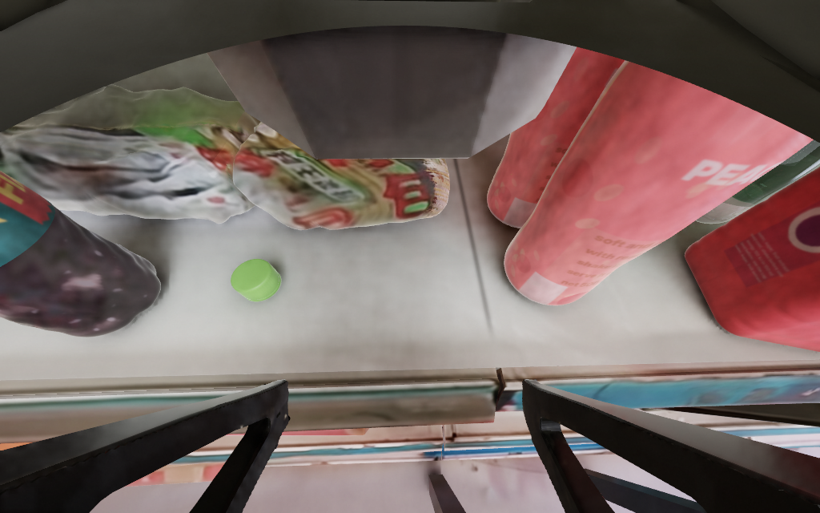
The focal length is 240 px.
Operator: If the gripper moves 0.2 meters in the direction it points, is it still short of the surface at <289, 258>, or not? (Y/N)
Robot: N
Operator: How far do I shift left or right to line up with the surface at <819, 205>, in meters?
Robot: 0.245 meters to the right
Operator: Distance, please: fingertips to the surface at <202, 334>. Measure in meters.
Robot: 0.170 meters
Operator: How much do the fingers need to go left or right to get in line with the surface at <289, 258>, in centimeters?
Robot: 10.4 centimeters to the left
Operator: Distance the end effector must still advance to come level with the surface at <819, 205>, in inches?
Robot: 2.1 inches
